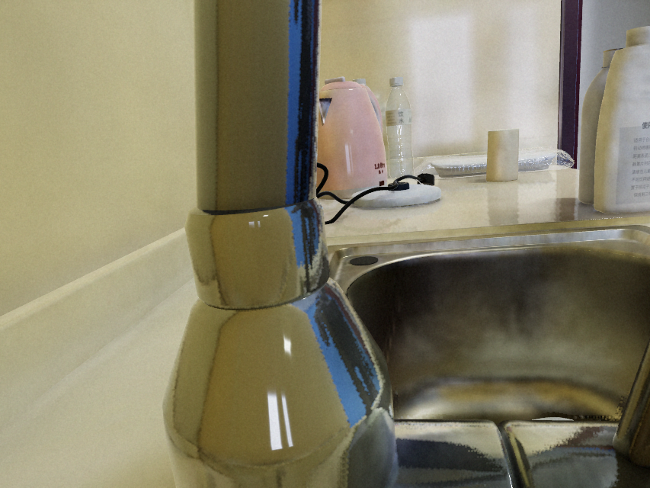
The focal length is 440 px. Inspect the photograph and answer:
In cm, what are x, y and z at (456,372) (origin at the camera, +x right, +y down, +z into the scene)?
(15.3, 14.9, 50.3)

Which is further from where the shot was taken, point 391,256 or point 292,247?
point 391,256

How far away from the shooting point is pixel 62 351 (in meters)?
0.28

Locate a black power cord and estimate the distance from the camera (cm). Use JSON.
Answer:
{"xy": [429, 181], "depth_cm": 86.9}

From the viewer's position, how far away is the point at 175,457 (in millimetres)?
71

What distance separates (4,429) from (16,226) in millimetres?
114

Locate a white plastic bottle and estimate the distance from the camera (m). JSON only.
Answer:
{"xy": [630, 98], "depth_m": 0.476}

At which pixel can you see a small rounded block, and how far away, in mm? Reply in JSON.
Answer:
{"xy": [500, 145], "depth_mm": 845}

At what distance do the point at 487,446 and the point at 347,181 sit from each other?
768 millimetres

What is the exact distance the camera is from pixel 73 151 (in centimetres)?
32.4

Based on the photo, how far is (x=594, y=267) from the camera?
43.8 cm

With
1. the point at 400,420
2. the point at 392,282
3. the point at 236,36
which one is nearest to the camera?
the point at 236,36

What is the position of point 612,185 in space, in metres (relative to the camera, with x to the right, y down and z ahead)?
(0.340, -0.069, 0.504)

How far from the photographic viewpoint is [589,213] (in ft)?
1.72

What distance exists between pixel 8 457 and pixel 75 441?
27 mm

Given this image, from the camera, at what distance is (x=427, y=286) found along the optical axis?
1.589 feet

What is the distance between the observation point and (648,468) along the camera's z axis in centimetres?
7.0

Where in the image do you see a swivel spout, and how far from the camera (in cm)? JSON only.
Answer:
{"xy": [241, 97], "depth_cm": 6.3}

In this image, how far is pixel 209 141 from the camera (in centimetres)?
6.6

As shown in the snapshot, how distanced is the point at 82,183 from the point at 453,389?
424 mm

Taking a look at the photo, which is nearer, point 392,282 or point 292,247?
point 292,247
